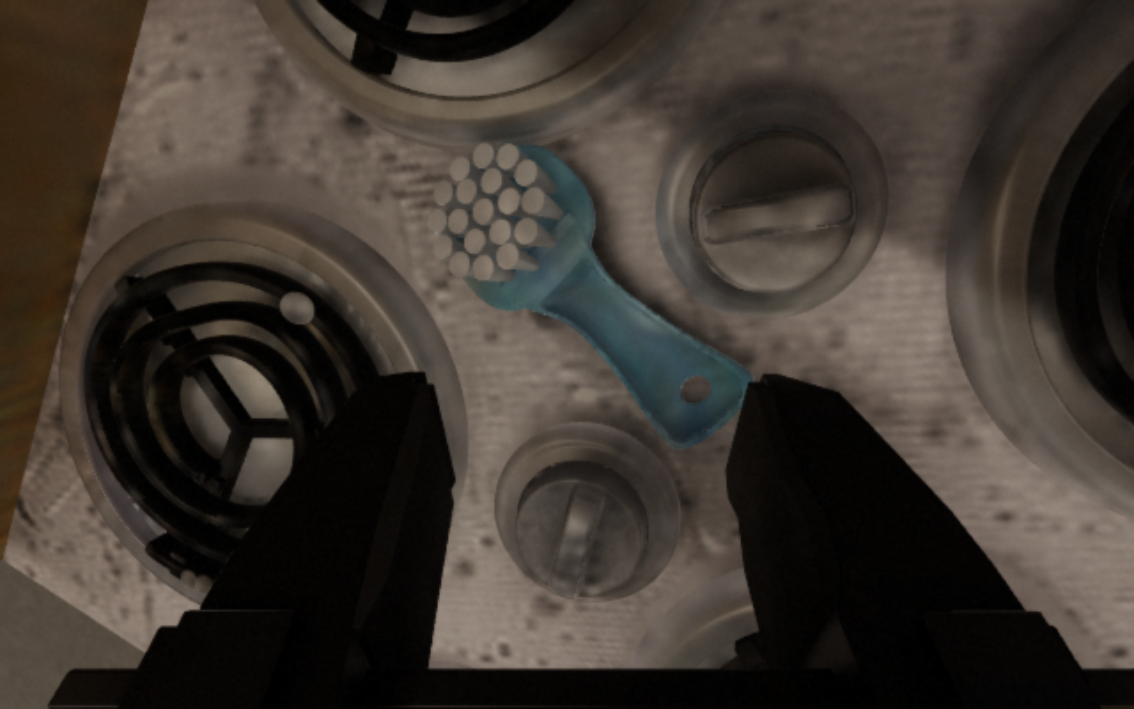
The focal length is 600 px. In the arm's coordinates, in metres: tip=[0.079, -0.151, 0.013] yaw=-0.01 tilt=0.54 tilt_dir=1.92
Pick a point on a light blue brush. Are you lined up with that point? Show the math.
Light blue brush: pixel (505, 243)
Going straight down, the gripper lands at: (635, 338)
Gap right in the picture ≈ -0.027 m
Gap up in the picture ≈ 0.025 m
Picture right, in the arm's axes = (cos(yaw), sin(yaw)) = (cos(-0.01), sin(-0.01)) = (1.000, -0.010)
Picture up, in the arm's axes = (-sin(yaw), cos(yaw)) = (0.010, 1.000)
Move = gap right × picture right + gap up × picture up = -0.027 × (1.000, -0.010) + 0.025 × (0.010, 1.000) = (-0.027, 0.025) m
Goal = tip + move = (0.079, -0.151) + (-0.027, 0.025) = (0.052, -0.126) m
Distance to move = √((-0.027)² + 0.025²) = 0.037 m
Lined up (within 0.02 m)? 0.037 ≥ 0.02, so no
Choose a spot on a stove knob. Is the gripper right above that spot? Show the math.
Stove knob: pixel (759, 229)
Going straight down, the gripper lands at: (635, 338)
Gap right in the picture ≈ 0.027 m
Gap up in the picture ≈ 0.027 m
Picture right, in the arm's axes = (cos(yaw), sin(yaw)) = (cos(-0.01), sin(-0.01)) = (1.000, -0.010)
Picture up, in the arm's axes = (-sin(yaw), cos(yaw)) = (0.010, 1.000)
Move = gap right × picture right + gap up × picture up = 0.027 × (1.000, -0.010) + 0.027 × (0.010, 1.000) = (0.027, 0.027) m
Goal = tip + move = (0.079, -0.151) + (0.027, 0.027) = (0.106, -0.124) m
Distance to move = √(0.027² + 0.027²) = 0.038 m
Lined up (within 0.02 m)? 0.038 ≥ 0.02, so no
